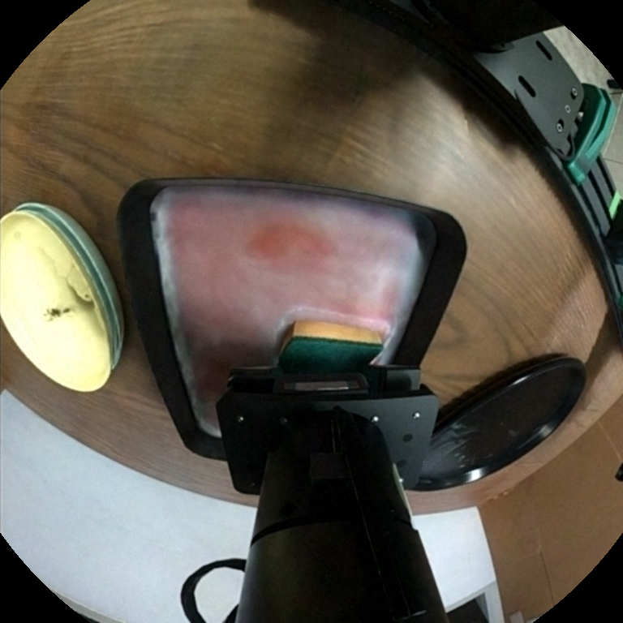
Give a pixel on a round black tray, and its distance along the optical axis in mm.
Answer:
(470, 450), 340 mm

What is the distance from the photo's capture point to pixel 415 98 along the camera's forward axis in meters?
0.111

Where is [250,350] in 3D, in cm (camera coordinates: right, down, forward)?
(-4.7, 3.0, 19.7)

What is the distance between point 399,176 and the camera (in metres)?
0.140

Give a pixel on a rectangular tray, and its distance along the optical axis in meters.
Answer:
(261, 272), 0.162 meters

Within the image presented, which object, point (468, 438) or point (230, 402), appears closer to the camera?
point (230, 402)

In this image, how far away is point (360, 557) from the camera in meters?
0.040

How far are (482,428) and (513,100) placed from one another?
38.7 centimetres

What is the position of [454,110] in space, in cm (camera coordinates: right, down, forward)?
(8.9, -12.5, 11.3)

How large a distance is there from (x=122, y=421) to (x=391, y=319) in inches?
15.19

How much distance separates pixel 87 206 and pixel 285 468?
0.718ft

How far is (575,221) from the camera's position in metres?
0.143

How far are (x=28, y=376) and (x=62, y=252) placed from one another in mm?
366

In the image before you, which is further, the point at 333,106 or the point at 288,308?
the point at 288,308

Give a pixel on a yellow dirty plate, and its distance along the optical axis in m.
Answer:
[62, 299], 0.157 m

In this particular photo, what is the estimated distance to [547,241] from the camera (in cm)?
15.6

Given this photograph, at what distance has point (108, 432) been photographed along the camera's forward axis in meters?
0.322

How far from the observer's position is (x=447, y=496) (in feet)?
1.690

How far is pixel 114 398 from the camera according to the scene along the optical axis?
26.2 centimetres

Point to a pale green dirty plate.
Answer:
[103, 268]

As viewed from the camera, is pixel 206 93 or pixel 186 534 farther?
pixel 186 534
